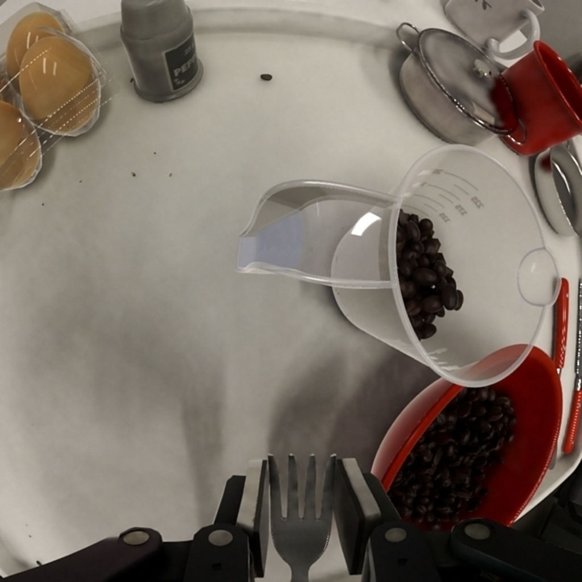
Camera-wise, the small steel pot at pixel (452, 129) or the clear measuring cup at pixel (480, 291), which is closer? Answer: clear measuring cup
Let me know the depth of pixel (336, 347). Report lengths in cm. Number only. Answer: 15.9
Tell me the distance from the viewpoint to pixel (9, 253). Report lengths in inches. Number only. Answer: 4.8
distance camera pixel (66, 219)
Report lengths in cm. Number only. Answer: 13.2
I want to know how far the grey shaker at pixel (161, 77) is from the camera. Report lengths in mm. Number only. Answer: 121
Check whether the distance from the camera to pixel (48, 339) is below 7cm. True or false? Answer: false
